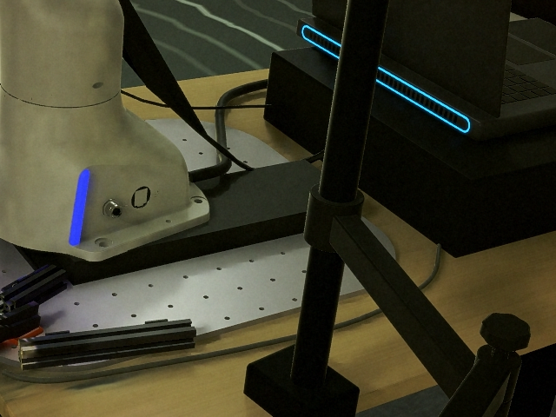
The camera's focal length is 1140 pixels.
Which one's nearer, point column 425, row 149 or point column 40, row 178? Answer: point column 40, row 178
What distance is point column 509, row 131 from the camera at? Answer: 127.6 cm
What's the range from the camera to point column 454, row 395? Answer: 62.6 cm
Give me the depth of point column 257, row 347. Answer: 102.2 cm
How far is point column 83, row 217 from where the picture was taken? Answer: 105.9 cm
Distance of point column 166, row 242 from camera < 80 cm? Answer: nope
